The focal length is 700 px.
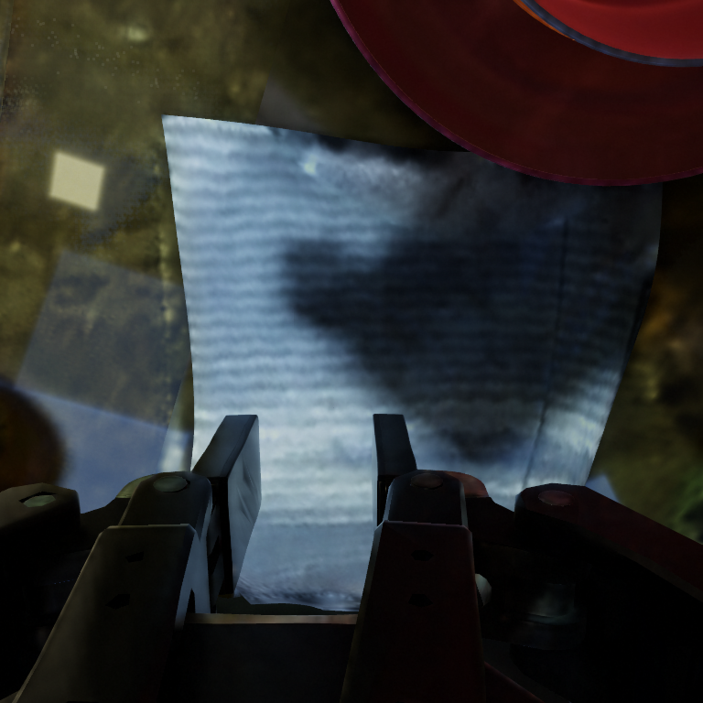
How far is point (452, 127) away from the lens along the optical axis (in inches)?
8.03

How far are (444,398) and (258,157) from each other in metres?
0.108

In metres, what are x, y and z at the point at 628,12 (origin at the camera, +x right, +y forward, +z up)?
(0.070, 0.178, 0.086)

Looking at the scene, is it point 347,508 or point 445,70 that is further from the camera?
point 347,508

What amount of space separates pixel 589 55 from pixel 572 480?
0.524 feet

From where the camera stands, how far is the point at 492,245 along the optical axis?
0.236 metres

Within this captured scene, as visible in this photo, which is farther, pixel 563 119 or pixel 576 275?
pixel 576 275

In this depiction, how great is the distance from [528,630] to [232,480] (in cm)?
5.3

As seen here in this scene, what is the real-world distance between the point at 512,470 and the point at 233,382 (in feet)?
0.366

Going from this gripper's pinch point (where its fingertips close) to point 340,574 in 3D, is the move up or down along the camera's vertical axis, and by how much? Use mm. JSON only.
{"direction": "down", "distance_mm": 69}

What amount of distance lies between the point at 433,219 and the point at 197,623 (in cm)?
17.6

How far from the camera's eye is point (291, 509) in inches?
10.97

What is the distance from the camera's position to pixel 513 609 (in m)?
0.104

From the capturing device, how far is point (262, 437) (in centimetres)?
27.1

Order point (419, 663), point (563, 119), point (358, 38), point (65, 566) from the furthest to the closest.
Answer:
point (563, 119), point (358, 38), point (65, 566), point (419, 663)

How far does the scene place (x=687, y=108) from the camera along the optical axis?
21.4 centimetres

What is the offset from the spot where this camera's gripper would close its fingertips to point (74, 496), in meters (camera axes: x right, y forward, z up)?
(-0.033, -0.051, 0.002)

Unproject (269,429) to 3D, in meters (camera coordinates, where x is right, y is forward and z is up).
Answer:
(-0.032, 0.270, -0.030)

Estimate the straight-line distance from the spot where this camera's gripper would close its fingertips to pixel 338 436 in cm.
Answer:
11.5

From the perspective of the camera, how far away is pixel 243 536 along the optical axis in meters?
0.134

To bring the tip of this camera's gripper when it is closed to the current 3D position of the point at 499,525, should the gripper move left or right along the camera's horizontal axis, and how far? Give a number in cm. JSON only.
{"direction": "right", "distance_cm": 3.1}

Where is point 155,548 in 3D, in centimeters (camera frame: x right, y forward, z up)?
(-2.3, 8.1, -2.3)

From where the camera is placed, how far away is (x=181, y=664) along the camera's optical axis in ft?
0.236

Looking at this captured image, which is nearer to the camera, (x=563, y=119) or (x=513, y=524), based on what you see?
(x=513, y=524)

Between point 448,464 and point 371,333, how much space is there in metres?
0.061

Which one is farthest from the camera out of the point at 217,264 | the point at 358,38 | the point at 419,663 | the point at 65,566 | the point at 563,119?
the point at 217,264

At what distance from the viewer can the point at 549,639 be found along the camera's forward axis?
10.1 cm
